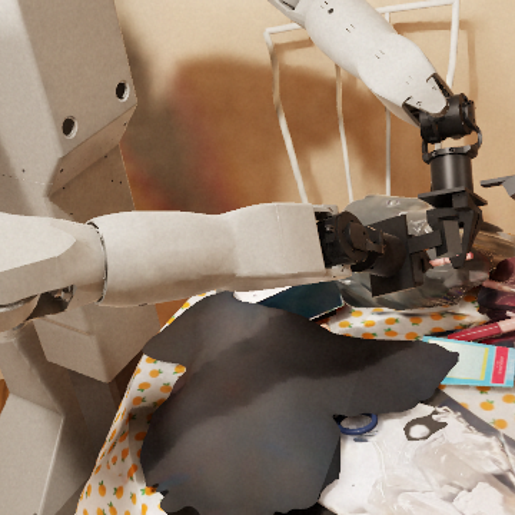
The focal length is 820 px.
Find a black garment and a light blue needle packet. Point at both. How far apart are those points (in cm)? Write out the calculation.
Black garment: pixel (266, 395), depth ≈ 108.8 cm
Light blue needle packet: pixel (487, 368), depth ≈ 113.1 cm
Gap in the image plane ≈ 30.8 cm
Depth gap = 113.1 - 108.8 = 4.3 cm
Distance = √(gap in the image plane² + depth gap²) = √(30.8² + 4.3²) = 31.1 cm
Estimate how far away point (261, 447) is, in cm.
104.6
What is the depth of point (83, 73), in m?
1.146
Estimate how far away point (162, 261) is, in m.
0.883
